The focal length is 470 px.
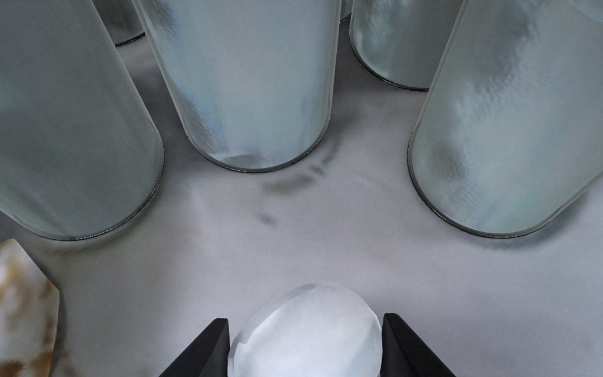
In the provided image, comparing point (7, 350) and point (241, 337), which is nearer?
point (241, 337)

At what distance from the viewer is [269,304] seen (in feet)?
0.367

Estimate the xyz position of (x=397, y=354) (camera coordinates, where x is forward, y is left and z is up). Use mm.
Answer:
(91, -18, -32)

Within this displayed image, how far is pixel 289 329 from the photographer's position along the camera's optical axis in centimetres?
10.2

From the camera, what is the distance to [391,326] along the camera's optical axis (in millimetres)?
99

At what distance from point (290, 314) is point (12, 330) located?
0.392 feet

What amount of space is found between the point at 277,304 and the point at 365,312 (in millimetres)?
20

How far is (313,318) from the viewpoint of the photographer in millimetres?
102

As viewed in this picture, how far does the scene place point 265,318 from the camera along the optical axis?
4.20 inches

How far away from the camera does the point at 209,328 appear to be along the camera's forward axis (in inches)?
4.03

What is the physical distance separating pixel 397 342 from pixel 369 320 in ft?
0.052

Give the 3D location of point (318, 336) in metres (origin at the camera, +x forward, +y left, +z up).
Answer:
(0.101, -0.004, -0.031)

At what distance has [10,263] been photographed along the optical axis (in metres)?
0.186

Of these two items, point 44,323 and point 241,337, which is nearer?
point 241,337

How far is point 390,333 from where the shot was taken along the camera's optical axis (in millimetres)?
99

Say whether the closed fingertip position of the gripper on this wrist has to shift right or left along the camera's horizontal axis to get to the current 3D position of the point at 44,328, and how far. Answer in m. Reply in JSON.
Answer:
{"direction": "left", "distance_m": 0.095}

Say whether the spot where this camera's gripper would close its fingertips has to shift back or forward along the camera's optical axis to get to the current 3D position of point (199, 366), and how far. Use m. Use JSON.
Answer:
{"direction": "back", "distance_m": 0.027}

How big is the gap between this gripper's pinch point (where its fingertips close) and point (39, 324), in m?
0.114

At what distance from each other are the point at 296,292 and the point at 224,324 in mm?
18

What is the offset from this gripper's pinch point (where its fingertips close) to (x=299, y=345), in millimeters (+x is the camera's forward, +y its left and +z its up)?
(-12, 1, 2)

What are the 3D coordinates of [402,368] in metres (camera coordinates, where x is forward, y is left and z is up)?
(0.087, -0.019, -0.033)

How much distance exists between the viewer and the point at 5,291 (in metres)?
0.177

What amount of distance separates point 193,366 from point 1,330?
0.120 metres

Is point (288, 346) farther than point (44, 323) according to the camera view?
No

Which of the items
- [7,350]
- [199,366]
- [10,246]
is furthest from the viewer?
[10,246]

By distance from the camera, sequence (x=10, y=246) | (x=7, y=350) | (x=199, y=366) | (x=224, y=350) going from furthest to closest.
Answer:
(x=10, y=246) > (x=7, y=350) > (x=224, y=350) > (x=199, y=366)
